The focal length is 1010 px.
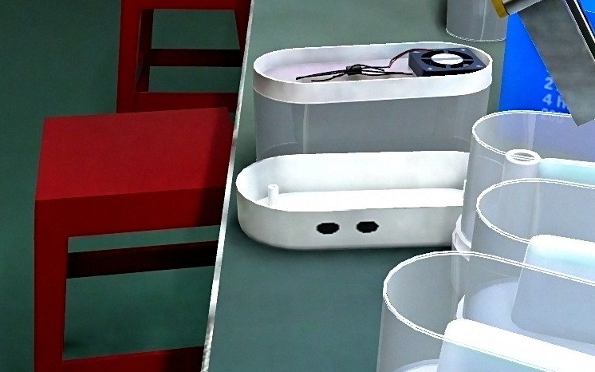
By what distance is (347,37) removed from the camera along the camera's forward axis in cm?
99.6

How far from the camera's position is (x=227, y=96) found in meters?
2.386

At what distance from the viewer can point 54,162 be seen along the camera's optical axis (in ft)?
4.720

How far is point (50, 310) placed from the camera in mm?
1390

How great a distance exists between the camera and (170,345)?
1.810 metres

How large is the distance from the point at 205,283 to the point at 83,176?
0.643 metres

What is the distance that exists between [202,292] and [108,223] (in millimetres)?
630

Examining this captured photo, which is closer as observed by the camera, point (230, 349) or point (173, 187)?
point (230, 349)

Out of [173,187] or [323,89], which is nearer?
[323,89]

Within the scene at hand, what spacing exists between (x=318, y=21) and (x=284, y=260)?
483 mm

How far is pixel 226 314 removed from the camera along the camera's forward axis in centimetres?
55.8

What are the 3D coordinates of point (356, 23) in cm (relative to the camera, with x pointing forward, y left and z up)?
(103.9, -6.0, 16.7)

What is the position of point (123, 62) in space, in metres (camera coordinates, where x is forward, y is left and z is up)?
(2.348, 0.403, 0.285)

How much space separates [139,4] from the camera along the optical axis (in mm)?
2300

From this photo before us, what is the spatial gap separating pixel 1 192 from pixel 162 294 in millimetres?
603

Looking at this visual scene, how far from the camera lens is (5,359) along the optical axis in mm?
1771

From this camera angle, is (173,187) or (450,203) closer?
(450,203)
